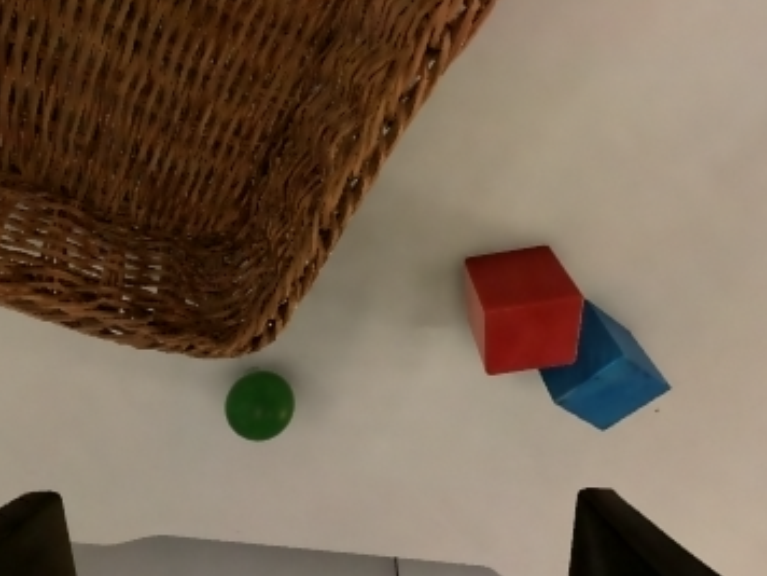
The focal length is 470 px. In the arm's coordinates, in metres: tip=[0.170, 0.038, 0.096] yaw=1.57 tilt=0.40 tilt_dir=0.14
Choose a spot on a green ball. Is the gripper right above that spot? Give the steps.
Green ball: pixel (263, 391)
Spot straight below the gripper: (327, 220)
Offset right in the picture: about -0.045 m
Offset up in the picture: about -0.141 m
Picture right, in the arm's axes = (cos(yaw), sin(yaw)) = (cos(1.57), sin(1.57)) = (0.001, 1.000)
Picture up, in the arm's axes = (-sin(yaw), cos(yaw)) = (-1.000, 0.001)
Move = offset right * picture right + offset up * picture up = -0.045 * (0.001, 1.000) + (-0.141) * (-1.000, 0.001) = (0.141, -0.045) m
New position = tip + move = (0.170, 0.038) + (0.141, -0.045) = (0.311, -0.007) m
Distance to move = sqrt(0.141^2 + (-0.045)^2) = 0.148 m
Lined up (within 0.02 m)? 0.148 >= 0.02, so no
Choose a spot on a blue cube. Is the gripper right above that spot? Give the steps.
Blue cube: pixel (625, 369)
Spot straight below the gripper: (327, 220)
Offset right in the picture: about 0.162 m
Offset up in the picture: about -0.111 m
Picture right, in the arm's axes = (cos(yaw), sin(yaw)) = (cos(1.57), sin(1.57)) = (0.001, 1.000)
Picture up, in the arm's axes = (-sin(yaw), cos(yaw)) = (-1.000, 0.001)
Move = offset right * picture right + offset up * picture up = 0.162 * (0.001, 1.000) + (-0.111) * (-1.000, 0.001) = (0.111, 0.162) m
New position = tip + move = (0.170, 0.038) + (0.111, 0.162) = (0.281, 0.200) m
Distance to move = sqrt(0.111^2 + 0.162^2) = 0.196 m
Lined up (within 0.02 m)? 0.196 >= 0.02, so no
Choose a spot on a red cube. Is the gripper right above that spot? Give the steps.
Red cube: pixel (531, 288)
Spot straight below the gripper: (327, 220)
Offset right in the picture: about 0.102 m
Offset up in the picture: about -0.060 m
Picture right, in the arm's axes = (cos(yaw), sin(yaw)) = (cos(1.57), sin(1.57)) = (0.001, 1.000)
Picture up, in the arm's axes = (-sin(yaw), cos(yaw)) = (-1.000, 0.001)
Move = offset right * picture right + offset up * picture up = 0.102 * (0.001, 1.000) + (-0.060) * (-1.000, 0.001) = (0.060, 0.102) m
New position = tip + move = (0.170, 0.038) + (0.060, 0.102) = (0.230, 0.140) m
Distance to move = sqrt(0.060^2 + 0.102^2) = 0.118 m
Lined up (within 0.02 m)? 0.118 >= 0.02, so no
